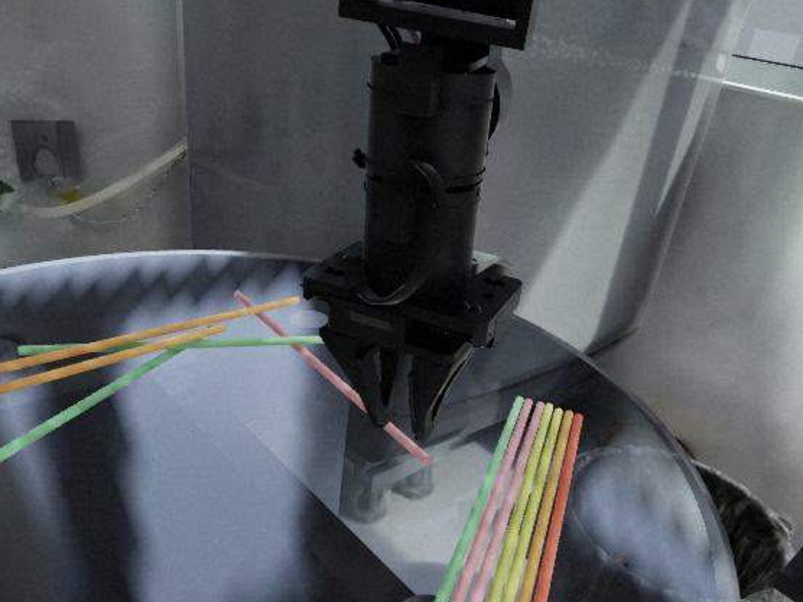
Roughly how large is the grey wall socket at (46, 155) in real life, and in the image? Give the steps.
True size ≈ 8.7 cm
Opposite edges: (44, 120), (48, 178)
Size in pixels = √((48 - 44)² + (178 - 120)²) = 58 px
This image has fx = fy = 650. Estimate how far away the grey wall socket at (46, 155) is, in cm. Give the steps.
Distance from the camera = focal length · true size / size in pixels = 650 · 8.7 / 58 = 97.5 cm
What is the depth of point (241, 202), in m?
0.960
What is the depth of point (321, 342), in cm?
49.7
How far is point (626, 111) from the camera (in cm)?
80.9
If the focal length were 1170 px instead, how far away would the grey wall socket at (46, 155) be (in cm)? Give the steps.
Distance from the camera = focal length · true size / size in pixels = 1170 · 8.7 / 58 = 175.5 cm
